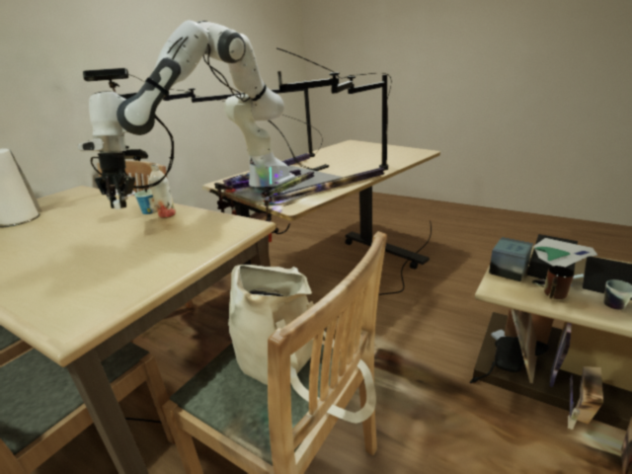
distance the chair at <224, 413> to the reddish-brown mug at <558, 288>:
1.2 m.
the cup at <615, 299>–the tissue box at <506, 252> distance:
0.4 m.
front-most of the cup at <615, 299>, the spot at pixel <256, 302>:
The spot at pixel <256, 302>.
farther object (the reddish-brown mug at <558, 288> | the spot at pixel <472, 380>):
The spot at pixel <472, 380>.
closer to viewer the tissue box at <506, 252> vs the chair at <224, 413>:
The chair.
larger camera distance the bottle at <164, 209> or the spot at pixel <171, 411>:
The bottle at <164, 209>.
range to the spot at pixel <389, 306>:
2.1 m.
